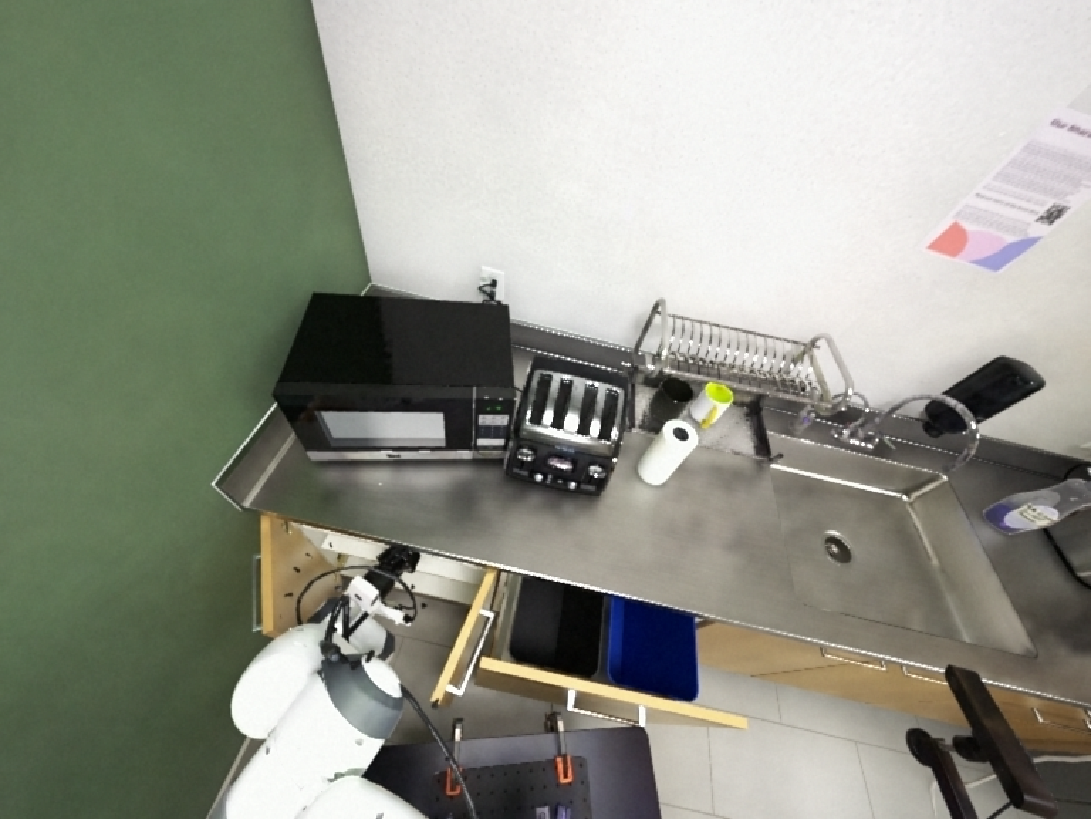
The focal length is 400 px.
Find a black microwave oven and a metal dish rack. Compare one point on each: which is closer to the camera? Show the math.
Black microwave oven: at (449, 359), depth ≈ 90.1 cm
Metal dish rack: at (747, 425), depth ≈ 124.0 cm
Comparison: 90.1 < 124.0
Closer to the camera: black microwave oven
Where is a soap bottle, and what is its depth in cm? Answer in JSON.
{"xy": [1064, 501], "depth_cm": 107.1}
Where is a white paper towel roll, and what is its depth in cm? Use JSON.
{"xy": [654, 458], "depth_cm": 103.8}
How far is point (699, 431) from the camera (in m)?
1.196
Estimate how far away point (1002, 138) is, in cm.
74.9
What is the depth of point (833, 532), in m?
1.315
